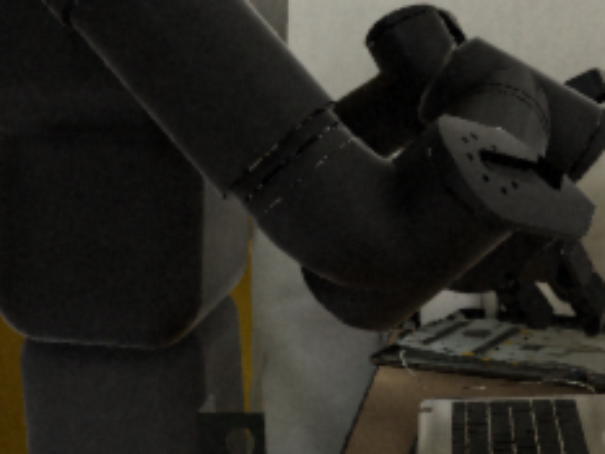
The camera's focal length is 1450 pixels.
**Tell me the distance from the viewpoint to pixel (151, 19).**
788 mm

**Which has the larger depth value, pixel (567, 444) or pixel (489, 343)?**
Pixel (489, 343)

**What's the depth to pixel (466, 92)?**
1030 mm

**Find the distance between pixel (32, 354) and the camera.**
1040 mm

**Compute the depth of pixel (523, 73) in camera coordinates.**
1044 mm

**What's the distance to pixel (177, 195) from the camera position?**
980 mm

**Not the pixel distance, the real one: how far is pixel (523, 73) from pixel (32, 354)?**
407 mm

